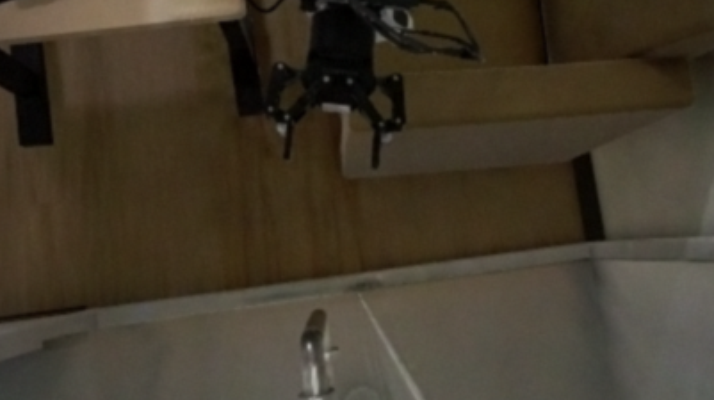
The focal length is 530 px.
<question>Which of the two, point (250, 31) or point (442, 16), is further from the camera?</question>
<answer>point (250, 31)</answer>
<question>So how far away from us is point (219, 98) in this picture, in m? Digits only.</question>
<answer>1.68</answer>
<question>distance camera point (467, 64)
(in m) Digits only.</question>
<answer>1.23</answer>
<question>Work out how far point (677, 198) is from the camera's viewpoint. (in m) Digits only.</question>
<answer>1.21</answer>
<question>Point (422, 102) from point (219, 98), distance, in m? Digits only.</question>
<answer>0.91</answer>
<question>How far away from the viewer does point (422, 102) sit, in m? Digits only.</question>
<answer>0.97</answer>
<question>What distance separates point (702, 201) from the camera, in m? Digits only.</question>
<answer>1.13</answer>
